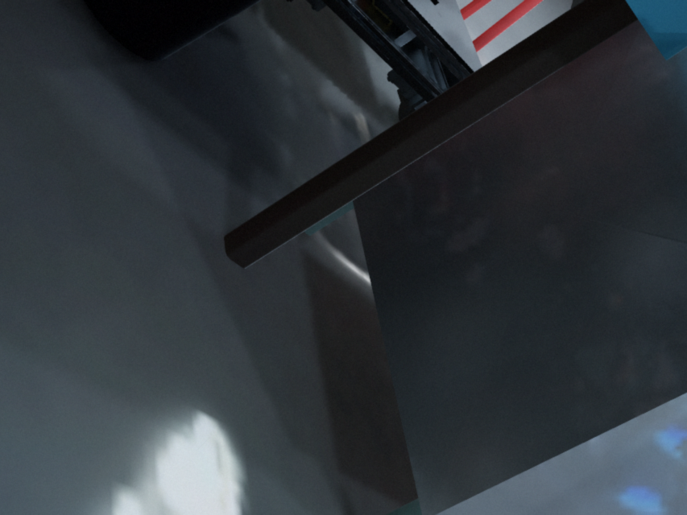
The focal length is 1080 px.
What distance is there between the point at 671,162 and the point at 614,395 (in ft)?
1.095

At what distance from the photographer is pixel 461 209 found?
5.349 ft

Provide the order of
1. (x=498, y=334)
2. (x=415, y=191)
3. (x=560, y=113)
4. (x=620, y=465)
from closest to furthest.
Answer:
(x=620, y=465), (x=498, y=334), (x=560, y=113), (x=415, y=191)

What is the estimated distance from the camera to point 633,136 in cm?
149.4

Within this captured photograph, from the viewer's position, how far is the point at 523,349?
143.9 centimetres

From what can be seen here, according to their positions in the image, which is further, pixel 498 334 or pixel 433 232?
pixel 433 232

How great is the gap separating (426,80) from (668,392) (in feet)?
4.377

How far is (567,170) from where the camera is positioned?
5.046 feet

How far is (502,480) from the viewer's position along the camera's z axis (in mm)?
1366

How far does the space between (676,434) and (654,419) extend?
58mm

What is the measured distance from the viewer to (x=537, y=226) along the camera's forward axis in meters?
1.524

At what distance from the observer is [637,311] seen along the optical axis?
1.360 metres

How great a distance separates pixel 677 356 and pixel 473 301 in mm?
326

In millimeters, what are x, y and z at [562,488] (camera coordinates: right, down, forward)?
(286, 302, 1403)

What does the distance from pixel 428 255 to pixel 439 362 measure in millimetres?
187

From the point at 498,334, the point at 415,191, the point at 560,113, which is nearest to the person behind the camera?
the point at 498,334

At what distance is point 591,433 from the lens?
131.9 centimetres

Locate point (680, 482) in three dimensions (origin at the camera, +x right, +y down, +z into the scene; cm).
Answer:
(45.5, 30.4, 144.5)

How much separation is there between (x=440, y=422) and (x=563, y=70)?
57.4cm

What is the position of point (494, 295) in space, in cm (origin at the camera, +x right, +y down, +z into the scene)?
(21.2, 5.4, 151.4)

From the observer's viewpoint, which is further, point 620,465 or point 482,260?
point 482,260

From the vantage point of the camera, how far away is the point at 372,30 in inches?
91.54

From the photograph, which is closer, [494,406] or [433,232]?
[494,406]
